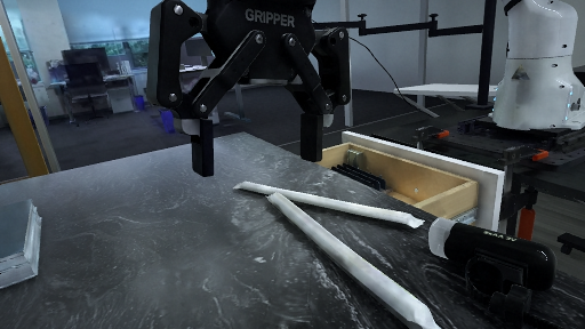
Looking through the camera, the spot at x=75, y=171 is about 23.6 inches away.
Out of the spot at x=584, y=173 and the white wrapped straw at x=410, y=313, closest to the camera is the white wrapped straw at x=410, y=313.
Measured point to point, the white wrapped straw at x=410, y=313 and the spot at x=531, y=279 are 3.5 inches apart.
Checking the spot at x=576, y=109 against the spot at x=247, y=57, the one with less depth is the spot at x=247, y=57.
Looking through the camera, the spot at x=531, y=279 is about 9.0 inches away.
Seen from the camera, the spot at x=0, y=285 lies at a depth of 11.6 inches.
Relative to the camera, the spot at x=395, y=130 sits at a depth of 37.3 inches.
